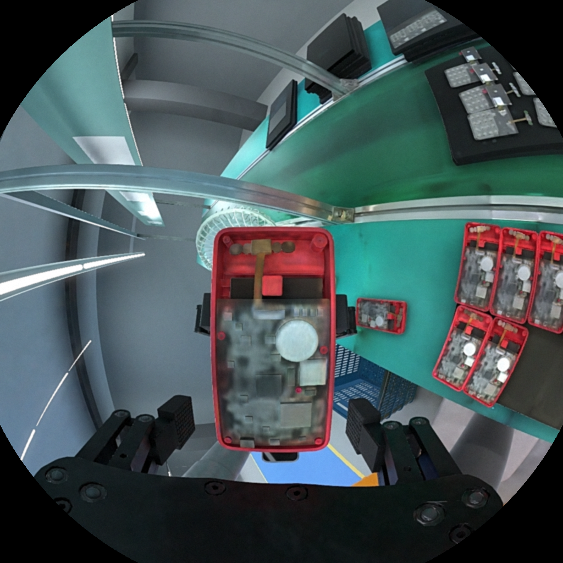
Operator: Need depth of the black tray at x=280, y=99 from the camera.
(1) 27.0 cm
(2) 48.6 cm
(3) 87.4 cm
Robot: 3
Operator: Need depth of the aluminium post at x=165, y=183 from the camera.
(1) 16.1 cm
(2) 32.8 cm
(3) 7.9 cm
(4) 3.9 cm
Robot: 2
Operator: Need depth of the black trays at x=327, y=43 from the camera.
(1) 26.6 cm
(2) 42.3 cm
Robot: 2
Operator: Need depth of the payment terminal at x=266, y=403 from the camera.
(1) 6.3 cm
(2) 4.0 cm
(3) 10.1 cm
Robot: 3
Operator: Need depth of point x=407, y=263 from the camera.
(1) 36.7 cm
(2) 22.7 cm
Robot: 1
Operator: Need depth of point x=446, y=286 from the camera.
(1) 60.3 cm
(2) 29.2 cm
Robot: 2
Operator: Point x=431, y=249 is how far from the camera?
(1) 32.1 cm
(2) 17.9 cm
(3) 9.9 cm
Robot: 1
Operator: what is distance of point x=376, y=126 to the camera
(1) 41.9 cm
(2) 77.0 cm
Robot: 1
